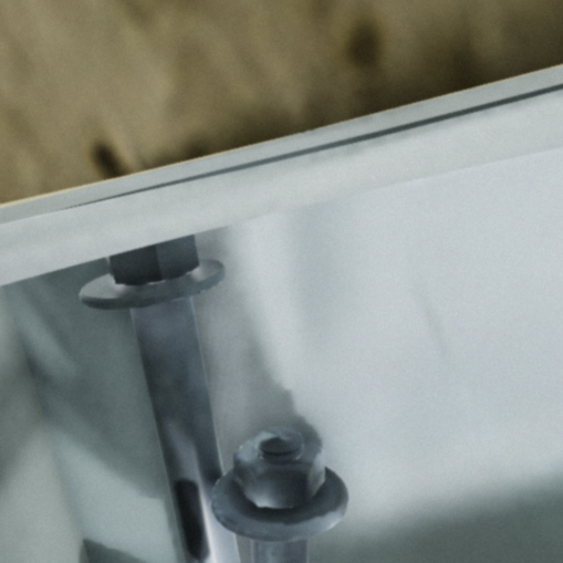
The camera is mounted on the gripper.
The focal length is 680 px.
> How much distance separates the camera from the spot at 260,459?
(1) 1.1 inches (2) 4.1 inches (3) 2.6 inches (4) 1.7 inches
2
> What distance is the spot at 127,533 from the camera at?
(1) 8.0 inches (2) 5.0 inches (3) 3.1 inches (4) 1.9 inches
2
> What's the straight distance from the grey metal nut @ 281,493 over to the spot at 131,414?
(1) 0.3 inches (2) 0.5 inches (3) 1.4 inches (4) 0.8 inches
3
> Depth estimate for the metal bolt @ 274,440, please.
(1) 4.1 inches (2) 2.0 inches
1
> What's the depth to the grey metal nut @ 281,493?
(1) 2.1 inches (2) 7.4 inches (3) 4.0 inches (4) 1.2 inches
3
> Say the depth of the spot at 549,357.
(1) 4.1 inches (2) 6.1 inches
1
